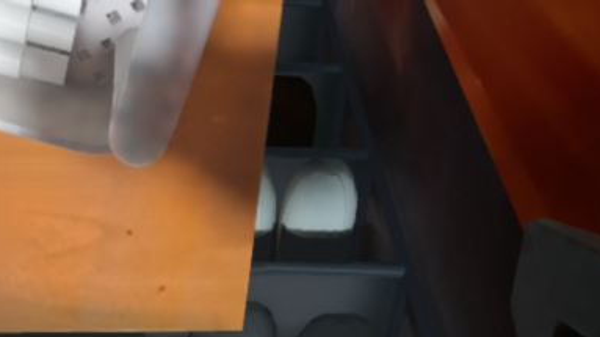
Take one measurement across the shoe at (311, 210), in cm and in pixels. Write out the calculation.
Actual span: about 8.0 cm
Edges: (280, 209), (355, 213)
Span in the image = sqrt((355 - 280)^2 + (213 - 209)^2) = 75 px
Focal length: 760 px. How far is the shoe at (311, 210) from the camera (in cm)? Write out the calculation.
Depth = focal length * actual span / span in the image = 760 * 8.0 / 75 = 81.1 cm
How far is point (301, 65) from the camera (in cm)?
89.5
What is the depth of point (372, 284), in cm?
68.8
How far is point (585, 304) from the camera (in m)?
0.081
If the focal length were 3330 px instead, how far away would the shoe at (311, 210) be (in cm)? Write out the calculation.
Depth = focal length * actual span / span in the image = 3330 * 8.0 / 75 = 355.2 cm
